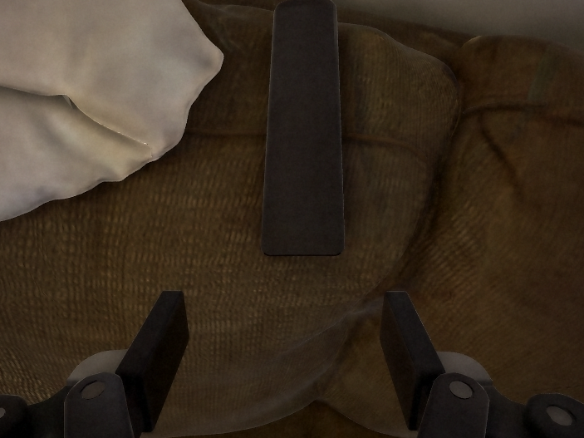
The camera's distance to the dark grey remote at [292, 186] comes out to 20.3 centimetres.
Pixel [63, 120] lies at roughly 20.3 centimetres from the camera.
The depth at pixel [290, 78] is 22.7 centimetres.
